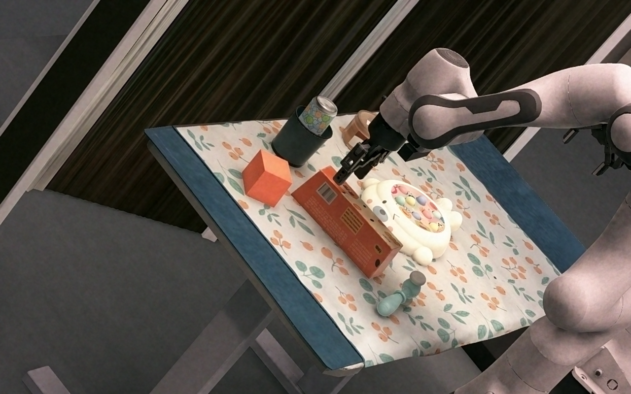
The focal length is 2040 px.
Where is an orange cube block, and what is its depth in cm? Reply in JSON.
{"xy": [263, 174], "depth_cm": 387.8}
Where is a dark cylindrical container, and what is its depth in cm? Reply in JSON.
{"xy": [286, 141], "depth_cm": 407.3}
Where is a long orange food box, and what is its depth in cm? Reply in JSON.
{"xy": [365, 230], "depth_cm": 394.6}
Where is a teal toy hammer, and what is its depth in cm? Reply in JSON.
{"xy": [383, 308], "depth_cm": 387.0}
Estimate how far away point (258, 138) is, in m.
4.10
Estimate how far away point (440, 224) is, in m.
4.21
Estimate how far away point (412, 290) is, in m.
3.94
